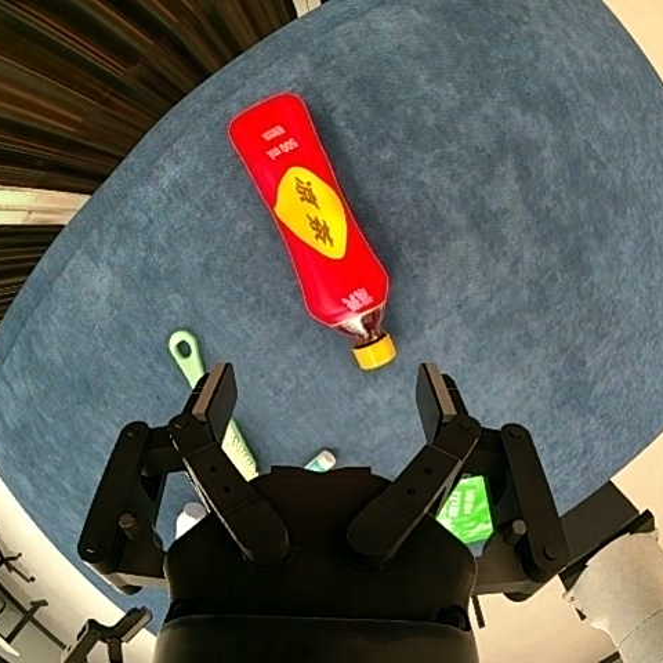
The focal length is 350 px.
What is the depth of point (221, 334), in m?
0.318
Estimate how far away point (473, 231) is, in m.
0.281
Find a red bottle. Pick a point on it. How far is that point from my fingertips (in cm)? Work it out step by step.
Where the fingertips would meet: pixel (325, 371), depth ~ 16.5 cm
Red bottle: pixel (283, 120), depth ~ 21.8 cm
Ahead = object depth - fingertip depth = 21.8 - 16.5 = 5.3 cm
Right of the fingertips ~ -3.2 cm
Down from the fingertips ~ -16.9 cm
Distance = sqrt(ahead**2 + right**2 + down**2) = sqrt(5.3**2 + (-3.2)**2 + (-16.9)**2) = 18.0 cm
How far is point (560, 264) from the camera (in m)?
0.279
